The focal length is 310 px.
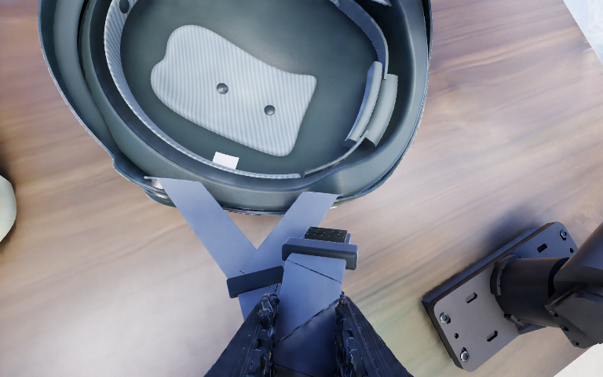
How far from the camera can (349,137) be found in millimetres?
220

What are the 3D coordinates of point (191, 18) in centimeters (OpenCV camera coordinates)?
(-9.8, -15.1, 27.9)

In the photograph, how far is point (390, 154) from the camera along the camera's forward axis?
211 millimetres

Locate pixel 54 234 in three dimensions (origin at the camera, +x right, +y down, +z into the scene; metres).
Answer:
(-0.214, 0.040, 0.272)

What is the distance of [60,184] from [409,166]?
0.354 meters

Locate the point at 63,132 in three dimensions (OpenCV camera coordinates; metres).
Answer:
(-0.222, -0.052, 0.293)

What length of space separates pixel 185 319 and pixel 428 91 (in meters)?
0.377

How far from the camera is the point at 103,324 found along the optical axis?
0.265 meters

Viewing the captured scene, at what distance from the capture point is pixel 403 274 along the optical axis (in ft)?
1.097

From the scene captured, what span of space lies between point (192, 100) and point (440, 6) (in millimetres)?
375

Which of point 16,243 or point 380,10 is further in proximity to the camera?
point 16,243

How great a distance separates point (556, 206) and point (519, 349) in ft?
0.609

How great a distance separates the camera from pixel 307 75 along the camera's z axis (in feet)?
1.010

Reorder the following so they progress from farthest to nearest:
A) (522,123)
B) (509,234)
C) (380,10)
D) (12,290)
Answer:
(522,123)
(509,234)
(12,290)
(380,10)

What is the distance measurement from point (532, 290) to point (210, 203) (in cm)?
29.0

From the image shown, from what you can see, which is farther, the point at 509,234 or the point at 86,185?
the point at 509,234

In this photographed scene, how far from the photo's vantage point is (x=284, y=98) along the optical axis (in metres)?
0.310

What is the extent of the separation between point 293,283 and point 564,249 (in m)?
0.397

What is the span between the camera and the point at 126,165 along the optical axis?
7.72 inches

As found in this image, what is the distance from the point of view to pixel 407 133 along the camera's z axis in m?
0.220

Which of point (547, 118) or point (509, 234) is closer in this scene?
point (509, 234)

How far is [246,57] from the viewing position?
0.996 feet

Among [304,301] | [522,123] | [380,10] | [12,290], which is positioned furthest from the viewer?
[522,123]
